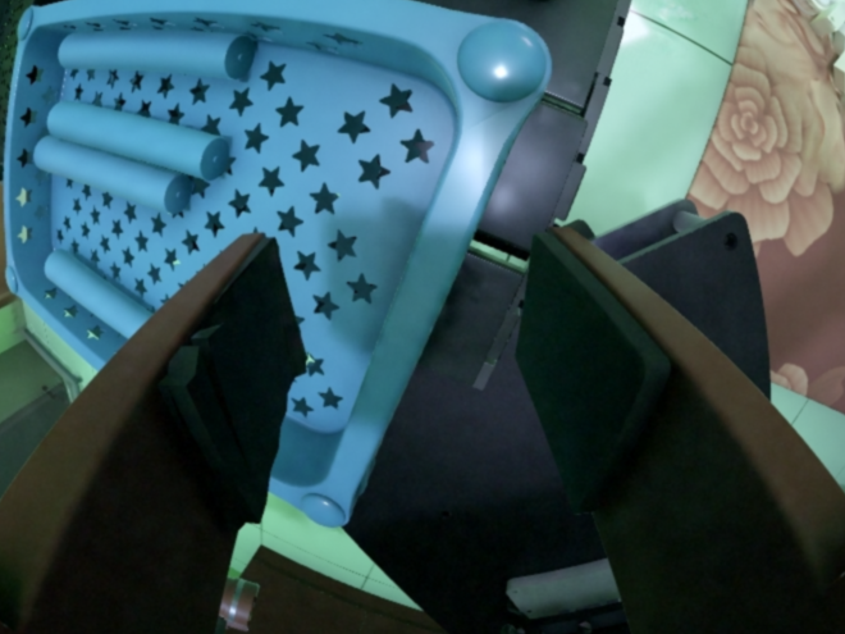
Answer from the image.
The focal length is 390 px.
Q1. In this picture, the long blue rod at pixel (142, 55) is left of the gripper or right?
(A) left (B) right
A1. A

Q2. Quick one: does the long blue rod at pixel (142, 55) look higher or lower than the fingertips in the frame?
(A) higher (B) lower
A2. A

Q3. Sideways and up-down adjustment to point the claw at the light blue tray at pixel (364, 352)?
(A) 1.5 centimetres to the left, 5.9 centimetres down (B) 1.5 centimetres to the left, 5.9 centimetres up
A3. A

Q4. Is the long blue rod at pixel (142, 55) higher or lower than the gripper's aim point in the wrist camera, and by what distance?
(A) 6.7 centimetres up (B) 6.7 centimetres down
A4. A

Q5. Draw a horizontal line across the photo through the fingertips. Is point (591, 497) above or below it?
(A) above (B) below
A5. B

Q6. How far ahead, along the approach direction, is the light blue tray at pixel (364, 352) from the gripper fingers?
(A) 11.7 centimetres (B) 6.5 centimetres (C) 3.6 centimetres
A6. B

